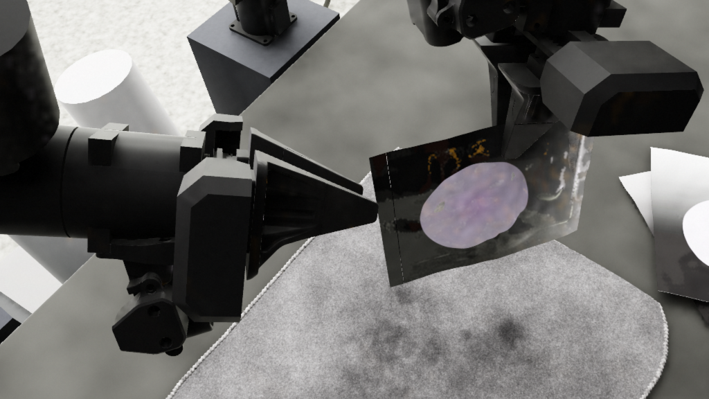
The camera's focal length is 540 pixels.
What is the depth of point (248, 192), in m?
0.207
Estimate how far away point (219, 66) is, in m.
0.698
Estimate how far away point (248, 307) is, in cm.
47.8
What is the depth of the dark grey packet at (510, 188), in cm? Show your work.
True size ≈ 14.6 cm
Edges: (394, 218), (587, 170)
Apparent size = √((587 − 394)² + (218 − 170)²) = 199 px
Distance = focal length × true size / apparent size = 540 × 14.6 / 199 = 39.6 cm
